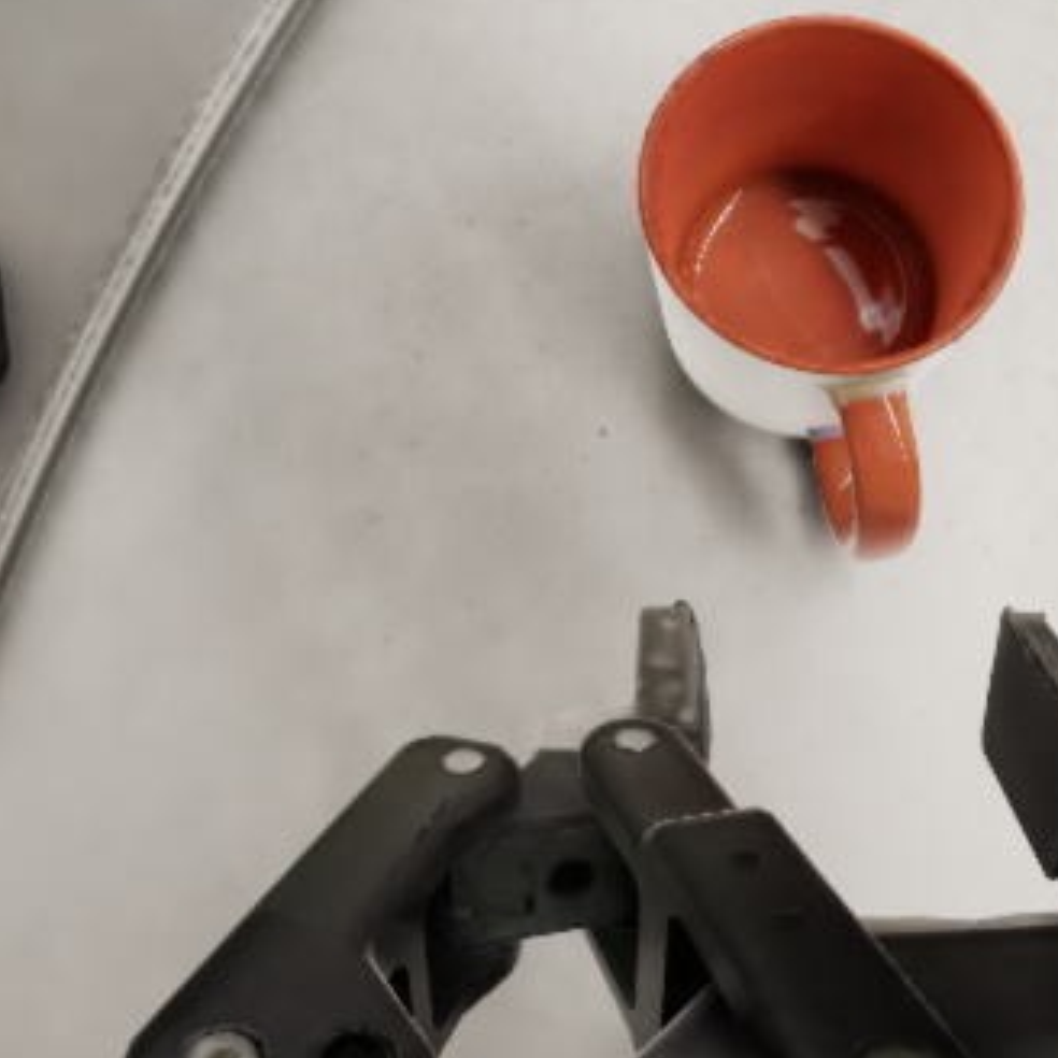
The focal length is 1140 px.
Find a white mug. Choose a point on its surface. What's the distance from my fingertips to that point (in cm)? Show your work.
Where the fingertips would meet: at (839, 666), depth ≈ 17.0 cm
White mug: at (885, 156), depth ≈ 28.1 cm
Forward = object depth - fingertip depth = 28.1 - 17.0 = 11.1 cm
Right of the fingertips ≈ 4.1 cm
Down from the fingertips ≈ -12.8 cm
Total distance = √(forward² + right² + down²) = √(11.1² + 4.1² + (-12.8)²) = 17.4 cm
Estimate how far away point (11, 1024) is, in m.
0.351
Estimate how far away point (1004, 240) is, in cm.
22.2
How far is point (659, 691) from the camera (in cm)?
13.8
